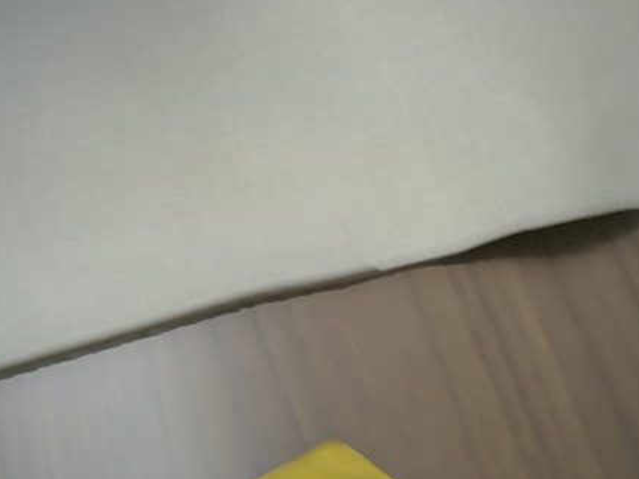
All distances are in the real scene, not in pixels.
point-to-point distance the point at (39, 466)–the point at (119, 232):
5.3 cm
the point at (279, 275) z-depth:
21.9 cm
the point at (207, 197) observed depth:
22.8 cm
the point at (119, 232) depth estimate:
22.3 cm
